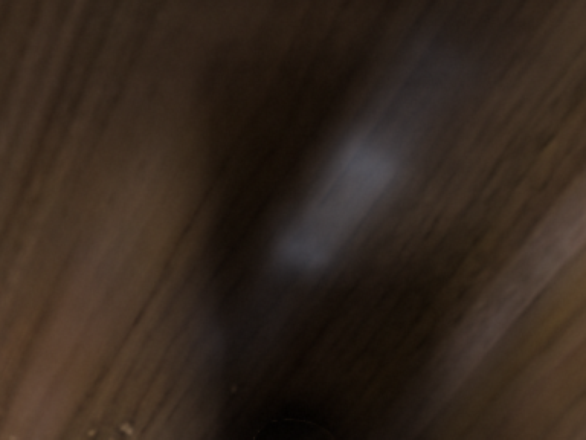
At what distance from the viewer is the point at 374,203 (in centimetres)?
10.8

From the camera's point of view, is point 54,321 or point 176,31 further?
point 54,321

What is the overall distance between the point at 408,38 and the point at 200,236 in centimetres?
6.5

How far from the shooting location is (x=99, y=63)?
0.105 meters

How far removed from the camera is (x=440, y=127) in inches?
4.05

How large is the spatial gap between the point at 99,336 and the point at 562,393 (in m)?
0.120

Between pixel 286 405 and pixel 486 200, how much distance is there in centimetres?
7.3

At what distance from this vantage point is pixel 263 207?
111mm

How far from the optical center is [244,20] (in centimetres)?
10.1

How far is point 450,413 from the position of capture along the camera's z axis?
0.121 m

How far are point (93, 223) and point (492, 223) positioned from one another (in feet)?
0.314

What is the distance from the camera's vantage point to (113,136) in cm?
10.9

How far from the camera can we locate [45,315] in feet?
0.402

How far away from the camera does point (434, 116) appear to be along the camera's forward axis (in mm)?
102

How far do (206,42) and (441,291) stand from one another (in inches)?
3.13

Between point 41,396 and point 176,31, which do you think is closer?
point 176,31

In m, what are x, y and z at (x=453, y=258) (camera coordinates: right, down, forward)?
(0.038, 0.009, 0.110)

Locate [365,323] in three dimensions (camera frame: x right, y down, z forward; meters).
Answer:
(0.018, 0.026, 0.116)

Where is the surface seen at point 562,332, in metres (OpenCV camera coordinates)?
(0.066, 0.027, 0.113)

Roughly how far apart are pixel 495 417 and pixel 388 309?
1.63 inches

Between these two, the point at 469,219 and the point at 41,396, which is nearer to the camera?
the point at 469,219
